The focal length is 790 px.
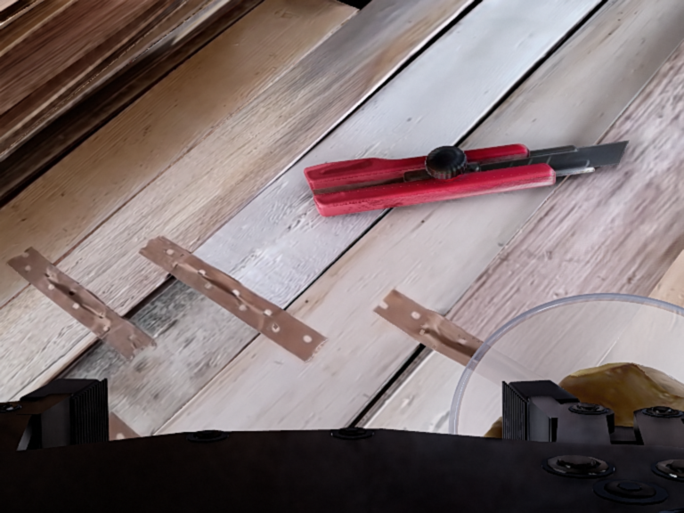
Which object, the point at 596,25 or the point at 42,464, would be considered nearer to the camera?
the point at 42,464

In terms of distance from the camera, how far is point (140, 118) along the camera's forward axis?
1.838 feet

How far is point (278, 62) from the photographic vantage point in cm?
57.0

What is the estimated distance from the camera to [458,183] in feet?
1.446

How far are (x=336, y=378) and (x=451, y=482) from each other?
31.6 centimetres

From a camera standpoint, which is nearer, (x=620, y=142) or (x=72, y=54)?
(x=620, y=142)

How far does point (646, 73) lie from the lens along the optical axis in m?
0.485

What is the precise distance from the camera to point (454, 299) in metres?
0.404

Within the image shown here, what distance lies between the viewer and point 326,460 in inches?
3.14

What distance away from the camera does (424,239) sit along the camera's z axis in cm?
43.4

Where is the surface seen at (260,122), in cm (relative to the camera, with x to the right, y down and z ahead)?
(-5.5, -9.0, 53.1)

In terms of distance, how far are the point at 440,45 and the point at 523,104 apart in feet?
0.303

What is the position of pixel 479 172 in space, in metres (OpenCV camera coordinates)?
(0.077, -0.047, 0.443)

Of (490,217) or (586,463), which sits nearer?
(586,463)

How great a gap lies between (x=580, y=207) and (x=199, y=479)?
38.3 centimetres

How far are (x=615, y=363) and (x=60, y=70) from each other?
1.373 ft

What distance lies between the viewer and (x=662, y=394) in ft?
1.042
